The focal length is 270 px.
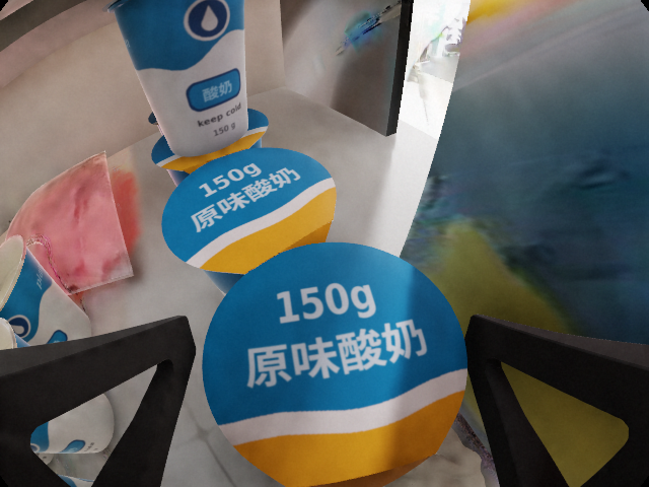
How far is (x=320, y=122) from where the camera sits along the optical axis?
1.114 feet

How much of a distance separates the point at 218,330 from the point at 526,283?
90 millimetres

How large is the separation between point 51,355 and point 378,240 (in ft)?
0.674

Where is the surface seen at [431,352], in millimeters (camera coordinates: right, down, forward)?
(30, 30, 68)

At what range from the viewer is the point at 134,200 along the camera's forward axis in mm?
249

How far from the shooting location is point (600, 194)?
37 millimetres

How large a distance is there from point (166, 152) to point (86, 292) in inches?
6.20

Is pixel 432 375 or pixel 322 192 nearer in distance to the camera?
pixel 432 375

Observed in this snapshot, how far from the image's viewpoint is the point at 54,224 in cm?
14.9

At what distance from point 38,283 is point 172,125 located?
13.3 centimetres

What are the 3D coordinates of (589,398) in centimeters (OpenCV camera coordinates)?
(4.7, 2.7, 2.6)

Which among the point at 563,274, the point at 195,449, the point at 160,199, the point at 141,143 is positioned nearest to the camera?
the point at 563,274

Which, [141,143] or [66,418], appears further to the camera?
[141,143]

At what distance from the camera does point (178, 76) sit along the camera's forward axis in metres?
0.092

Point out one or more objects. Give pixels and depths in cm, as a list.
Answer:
- sealed cup (312, 342): 7.1 cm

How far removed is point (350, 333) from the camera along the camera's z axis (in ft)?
0.239

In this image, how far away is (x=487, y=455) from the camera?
4.25 inches

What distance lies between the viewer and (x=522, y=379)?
72mm
